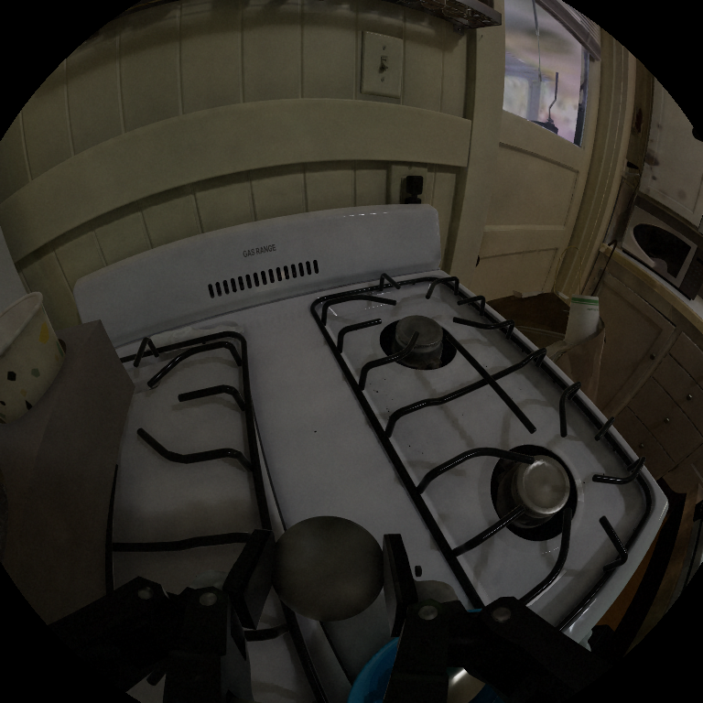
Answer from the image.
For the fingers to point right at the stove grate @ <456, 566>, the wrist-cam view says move down.
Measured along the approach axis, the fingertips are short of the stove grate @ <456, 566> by 52mm.
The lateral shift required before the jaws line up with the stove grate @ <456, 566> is 82mm to the right.
